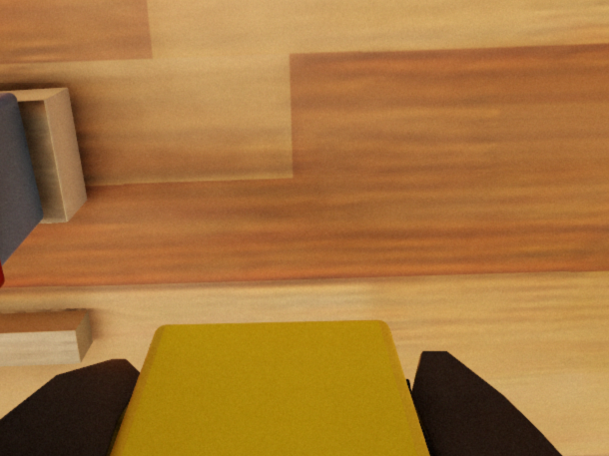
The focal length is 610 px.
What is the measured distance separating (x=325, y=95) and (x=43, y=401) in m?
0.100

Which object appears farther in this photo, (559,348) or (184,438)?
(559,348)

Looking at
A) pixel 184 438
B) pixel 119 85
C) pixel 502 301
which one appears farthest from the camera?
pixel 502 301

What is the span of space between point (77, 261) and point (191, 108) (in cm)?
5.2

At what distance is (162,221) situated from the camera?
0.153 m

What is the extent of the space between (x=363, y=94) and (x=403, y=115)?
1.1cm

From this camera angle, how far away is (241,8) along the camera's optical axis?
134mm

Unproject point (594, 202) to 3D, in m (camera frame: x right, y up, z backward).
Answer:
(0.073, 0.007, -0.156)

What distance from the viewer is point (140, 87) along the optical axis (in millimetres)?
140

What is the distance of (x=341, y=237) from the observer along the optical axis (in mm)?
157

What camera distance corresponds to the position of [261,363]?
66 mm

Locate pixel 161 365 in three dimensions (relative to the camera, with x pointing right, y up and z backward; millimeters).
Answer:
(-16, -15, -66)

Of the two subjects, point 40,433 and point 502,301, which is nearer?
point 40,433

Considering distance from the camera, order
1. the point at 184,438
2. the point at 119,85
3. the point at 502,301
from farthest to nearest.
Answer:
1. the point at 502,301
2. the point at 119,85
3. the point at 184,438

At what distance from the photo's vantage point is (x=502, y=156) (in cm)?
15.0

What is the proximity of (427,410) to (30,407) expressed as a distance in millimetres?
41

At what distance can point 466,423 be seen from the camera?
6.4 centimetres

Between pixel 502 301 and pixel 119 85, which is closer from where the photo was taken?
pixel 119 85

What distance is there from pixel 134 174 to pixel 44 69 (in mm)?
32

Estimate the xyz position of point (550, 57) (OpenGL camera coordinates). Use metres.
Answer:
(0.057, 0.040, -0.141)

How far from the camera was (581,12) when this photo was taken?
13.8 centimetres

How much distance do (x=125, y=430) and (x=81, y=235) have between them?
0.107m

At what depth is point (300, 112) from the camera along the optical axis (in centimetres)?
14.4
